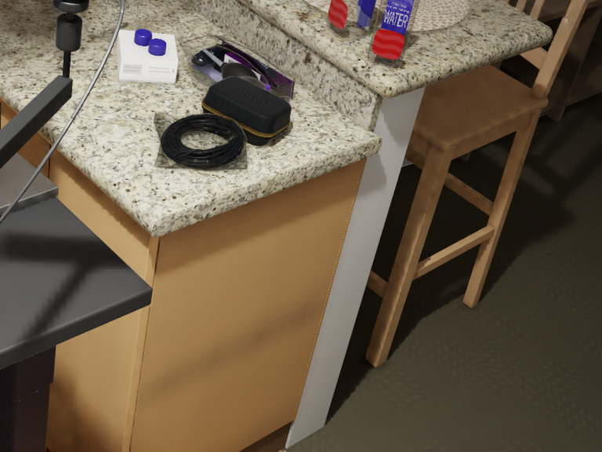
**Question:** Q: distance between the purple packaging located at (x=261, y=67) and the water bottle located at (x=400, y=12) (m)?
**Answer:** Around 0.26 m.

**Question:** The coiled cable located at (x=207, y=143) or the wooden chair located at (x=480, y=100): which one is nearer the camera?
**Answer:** The coiled cable is closer to the camera.

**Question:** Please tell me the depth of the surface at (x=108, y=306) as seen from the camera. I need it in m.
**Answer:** About 1.25 m.

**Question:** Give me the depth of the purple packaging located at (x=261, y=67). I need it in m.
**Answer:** It's 1.79 m away.

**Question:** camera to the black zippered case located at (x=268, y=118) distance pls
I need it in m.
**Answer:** It's roughly 1.68 m from the lens.

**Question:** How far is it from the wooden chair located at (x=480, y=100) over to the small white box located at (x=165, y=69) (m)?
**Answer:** Close to 0.86 m.

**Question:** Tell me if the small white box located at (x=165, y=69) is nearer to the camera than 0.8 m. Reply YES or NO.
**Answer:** NO.

